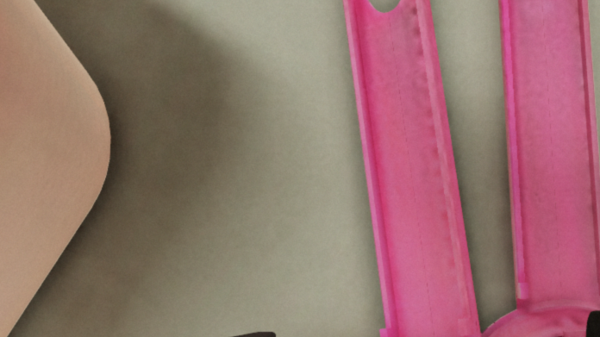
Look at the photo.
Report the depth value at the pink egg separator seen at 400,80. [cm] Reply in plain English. Along the camera's viewing axis, the pink egg separator seen at 400,80 is 23.6 centimeters out.
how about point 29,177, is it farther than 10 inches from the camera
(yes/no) No
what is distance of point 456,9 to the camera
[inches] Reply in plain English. Point 456,9 is at a depth of 9.8 inches.
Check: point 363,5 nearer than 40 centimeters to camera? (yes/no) Yes
